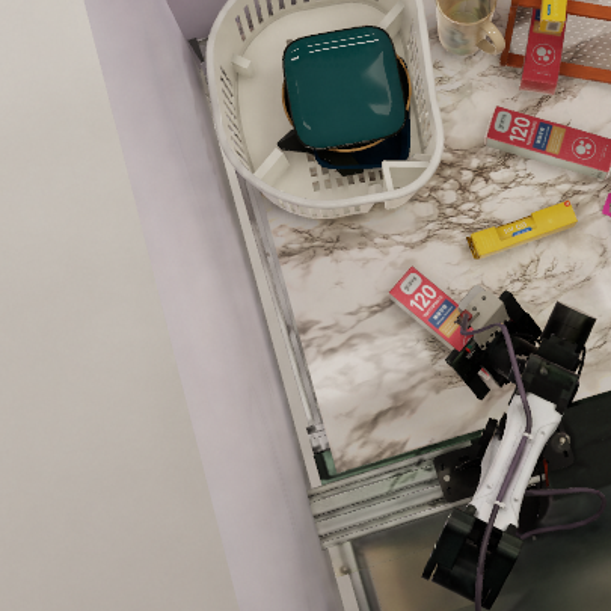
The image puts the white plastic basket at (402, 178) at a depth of 1.81 m.
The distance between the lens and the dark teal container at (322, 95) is 1.84 m.
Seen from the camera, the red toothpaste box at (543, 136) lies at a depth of 1.83 m.
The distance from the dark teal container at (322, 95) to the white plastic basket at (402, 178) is 0.18 m.
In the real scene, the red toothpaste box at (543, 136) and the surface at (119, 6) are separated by 0.83 m, point to point.
